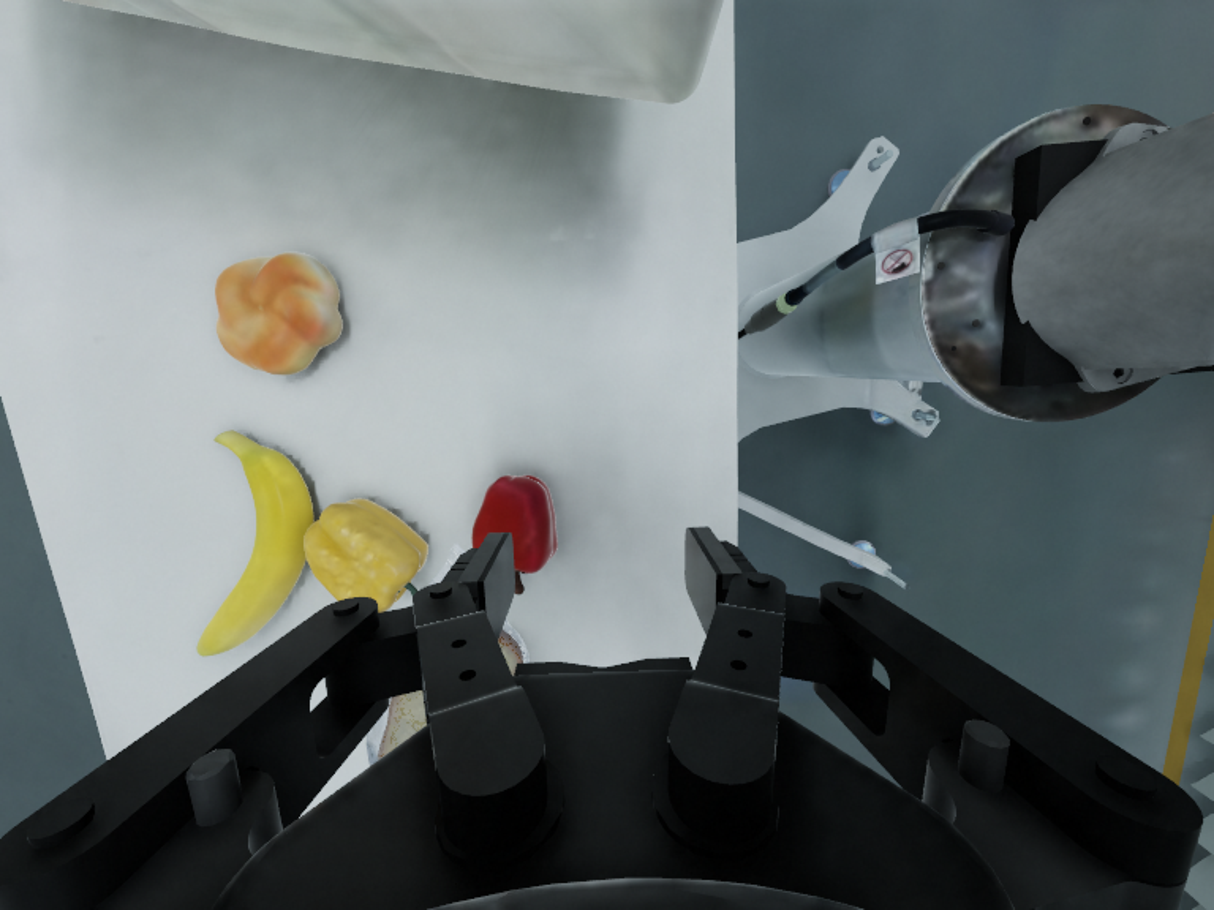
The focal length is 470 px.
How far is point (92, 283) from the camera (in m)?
0.369
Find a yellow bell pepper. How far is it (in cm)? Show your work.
Position in the image: (339, 560)
Opposite edges: (320, 516), (405, 592)
Size in the image = sqrt((405 - 320)^2 + (592 - 516)^2) = 114 px
True size: about 9.2 cm
Distance from the camera = focal length * true size / size in the image = 470 * 9.2 / 114 = 37.9 cm
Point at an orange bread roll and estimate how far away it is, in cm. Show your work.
Position in the image: (266, 307)
Opposite edges: (216, 320), (338, 308)
Size in the image = sqrt((338 - 216)^2 + (320 - 308)^2) = 123 px
True size: about 8.8 cm
Distance from the camera = focal length * true size / size in the image = 470 * 8.8 / 123 = 33.6 cm
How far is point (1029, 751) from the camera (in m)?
0.061
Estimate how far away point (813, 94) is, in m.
1.022
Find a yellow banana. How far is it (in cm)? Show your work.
Position in the image: (274, 582)
Opposite edges: (250, 638), (266, 447)
Size in the image = sqrt((266 - 250)^2 + (638 - 447)^2) = 192 px
True size: about 16.6 cm
Distance from the camera = focal length * true size / size in the image = 470 * 16.6 / 192 = 40.6 cm
